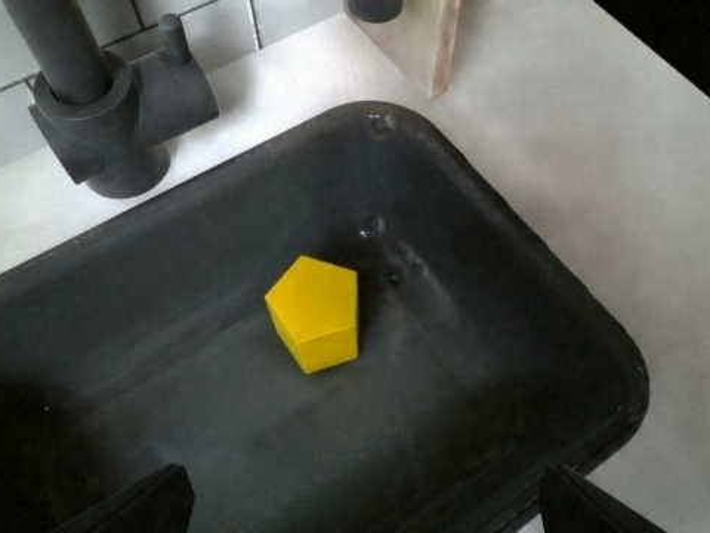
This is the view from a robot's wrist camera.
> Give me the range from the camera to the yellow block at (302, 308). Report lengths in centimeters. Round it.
26cm.
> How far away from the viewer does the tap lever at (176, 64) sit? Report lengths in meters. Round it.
Approximately 0.24m.
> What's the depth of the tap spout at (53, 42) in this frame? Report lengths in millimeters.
197mm, roughly.
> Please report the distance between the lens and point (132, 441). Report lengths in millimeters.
Its depth is about 273mm.
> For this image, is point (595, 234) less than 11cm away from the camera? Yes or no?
No
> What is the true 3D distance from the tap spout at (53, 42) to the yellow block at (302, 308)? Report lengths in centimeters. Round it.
Just about 13cm.
